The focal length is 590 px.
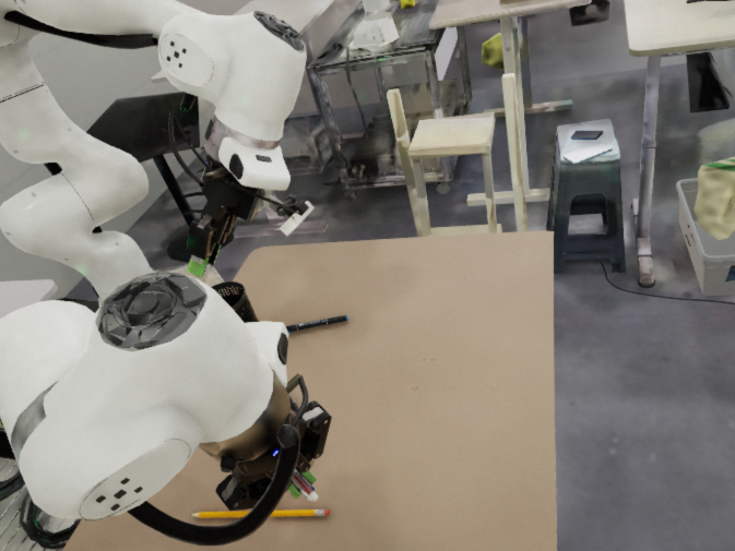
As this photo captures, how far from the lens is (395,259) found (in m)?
1.086

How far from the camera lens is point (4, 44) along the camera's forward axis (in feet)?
2.932

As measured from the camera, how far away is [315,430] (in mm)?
601

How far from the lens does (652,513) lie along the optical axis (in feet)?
4.938

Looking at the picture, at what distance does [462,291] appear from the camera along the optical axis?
3.182ft

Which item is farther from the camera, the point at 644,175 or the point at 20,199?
the point at 644,175

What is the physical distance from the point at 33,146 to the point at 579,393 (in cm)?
160.6

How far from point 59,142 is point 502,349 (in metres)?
0.792

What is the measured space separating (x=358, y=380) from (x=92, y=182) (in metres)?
0.587

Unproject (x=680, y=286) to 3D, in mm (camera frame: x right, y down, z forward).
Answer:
(1132, 40, 2124)

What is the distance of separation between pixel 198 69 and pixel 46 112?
1.404 ft

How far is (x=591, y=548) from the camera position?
1471 millimetres

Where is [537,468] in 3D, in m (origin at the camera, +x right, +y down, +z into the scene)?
(0.199, 0.226, 0.687)

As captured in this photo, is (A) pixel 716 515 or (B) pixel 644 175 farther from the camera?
(B) pixel 644 175

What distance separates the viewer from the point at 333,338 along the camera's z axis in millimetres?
950

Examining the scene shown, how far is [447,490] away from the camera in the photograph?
0.691 m
